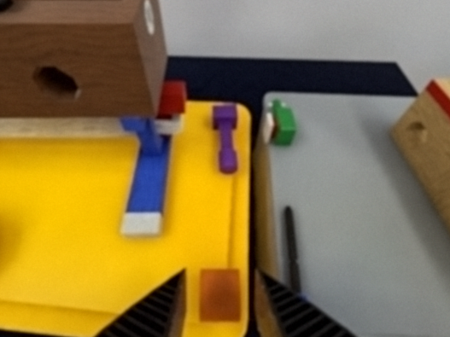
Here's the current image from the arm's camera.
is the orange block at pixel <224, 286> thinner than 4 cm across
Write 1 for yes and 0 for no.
1
